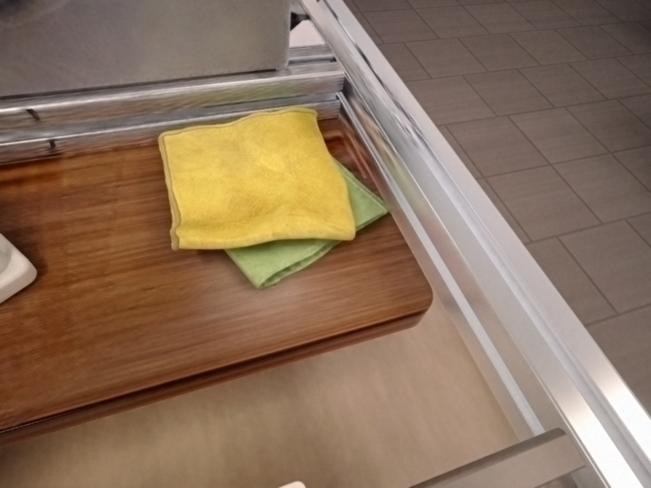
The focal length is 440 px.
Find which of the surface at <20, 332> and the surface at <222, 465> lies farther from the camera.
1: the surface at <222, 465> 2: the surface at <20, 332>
1
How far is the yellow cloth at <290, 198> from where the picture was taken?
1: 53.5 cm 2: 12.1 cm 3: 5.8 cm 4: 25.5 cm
4
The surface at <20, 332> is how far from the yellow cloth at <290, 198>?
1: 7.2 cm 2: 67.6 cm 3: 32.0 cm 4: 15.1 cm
4
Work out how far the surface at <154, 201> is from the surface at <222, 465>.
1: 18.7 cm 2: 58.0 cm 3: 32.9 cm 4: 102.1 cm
1
